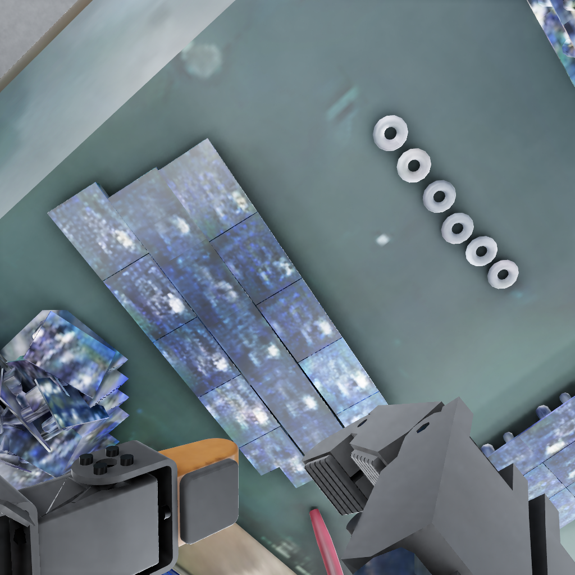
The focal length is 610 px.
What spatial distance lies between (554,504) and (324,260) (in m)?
0.219

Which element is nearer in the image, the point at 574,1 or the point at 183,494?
the point at 183,494

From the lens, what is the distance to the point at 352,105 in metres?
0.282

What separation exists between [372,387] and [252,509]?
11.8cm

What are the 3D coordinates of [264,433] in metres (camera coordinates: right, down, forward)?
(-0.013, 0.081, 0.340)

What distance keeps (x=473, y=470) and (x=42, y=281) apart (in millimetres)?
249

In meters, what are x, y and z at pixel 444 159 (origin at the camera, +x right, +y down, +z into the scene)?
(0.076, -0.062, 0.296)

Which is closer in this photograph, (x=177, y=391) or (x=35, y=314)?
(x=35, y=314)

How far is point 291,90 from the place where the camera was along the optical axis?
0.909ft

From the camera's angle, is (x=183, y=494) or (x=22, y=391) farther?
(x=22, y=391)

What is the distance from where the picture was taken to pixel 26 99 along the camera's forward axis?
271mm

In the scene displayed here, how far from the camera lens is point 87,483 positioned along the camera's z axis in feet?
0.548

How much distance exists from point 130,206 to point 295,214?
0.079 metres

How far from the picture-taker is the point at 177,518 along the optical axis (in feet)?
0.604

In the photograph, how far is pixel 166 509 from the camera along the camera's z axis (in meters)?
0.183

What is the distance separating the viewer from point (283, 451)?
346mm

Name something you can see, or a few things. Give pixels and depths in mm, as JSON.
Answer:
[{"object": "strip board", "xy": [321, 365], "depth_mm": 324}, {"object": "blue strips", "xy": [284, 375], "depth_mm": 325}]

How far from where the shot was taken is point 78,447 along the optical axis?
0.328 metres
